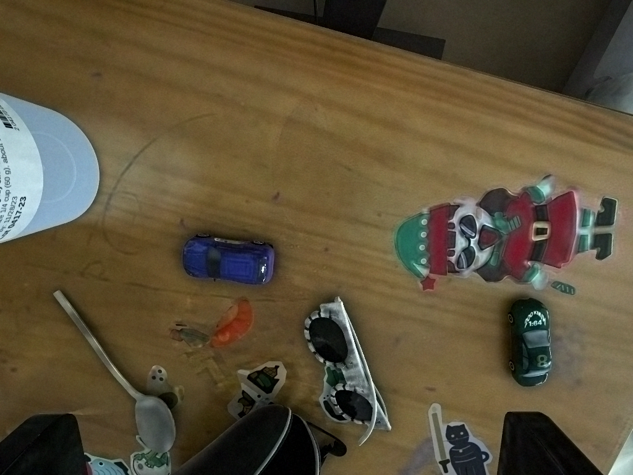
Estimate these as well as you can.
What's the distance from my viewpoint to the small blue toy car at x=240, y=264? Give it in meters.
0.228
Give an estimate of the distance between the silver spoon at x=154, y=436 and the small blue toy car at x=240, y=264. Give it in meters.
0.181
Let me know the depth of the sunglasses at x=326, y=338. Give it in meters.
0.248
